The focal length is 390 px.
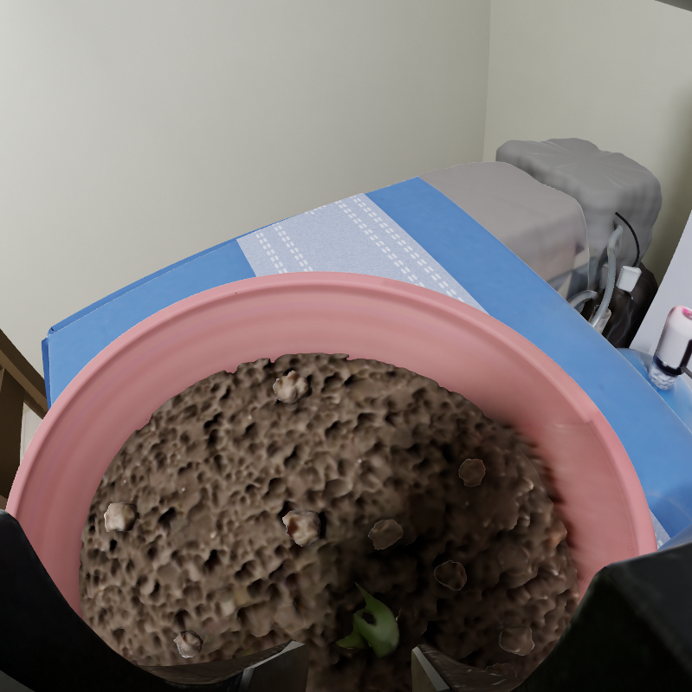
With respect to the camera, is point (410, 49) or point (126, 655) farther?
point (410, 49)

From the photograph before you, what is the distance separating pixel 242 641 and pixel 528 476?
17.0cm

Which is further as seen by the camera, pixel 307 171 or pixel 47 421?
pixel 307 171

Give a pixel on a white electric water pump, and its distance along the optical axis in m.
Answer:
(673,346), 0.464 m

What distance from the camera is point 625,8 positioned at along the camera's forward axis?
0.76 meters

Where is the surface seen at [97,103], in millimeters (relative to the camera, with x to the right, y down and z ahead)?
(-833, -803, 952)

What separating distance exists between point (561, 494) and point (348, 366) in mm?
141

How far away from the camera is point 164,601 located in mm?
158

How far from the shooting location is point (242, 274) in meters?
0.41

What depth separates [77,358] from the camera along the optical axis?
360 millimetres

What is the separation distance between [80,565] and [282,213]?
158.9 centimetres

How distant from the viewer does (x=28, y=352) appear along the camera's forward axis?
52.32 inches

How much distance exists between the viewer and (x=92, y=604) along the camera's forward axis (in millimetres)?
157

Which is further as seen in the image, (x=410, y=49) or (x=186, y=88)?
(x=410, y=49)

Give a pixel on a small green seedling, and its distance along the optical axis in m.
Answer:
(359,637), 0.144 m

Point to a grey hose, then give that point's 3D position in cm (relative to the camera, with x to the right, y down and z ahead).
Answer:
[610,277], at (48.5, -13.4, 60.6)

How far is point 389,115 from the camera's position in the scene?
1.50m

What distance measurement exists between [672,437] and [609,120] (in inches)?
57.73

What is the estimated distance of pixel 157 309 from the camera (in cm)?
38.9

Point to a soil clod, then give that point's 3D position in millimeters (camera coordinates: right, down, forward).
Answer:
(303, 532), at (-21, 86, 169)

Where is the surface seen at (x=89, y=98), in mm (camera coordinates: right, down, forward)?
(-854, -815, 926)
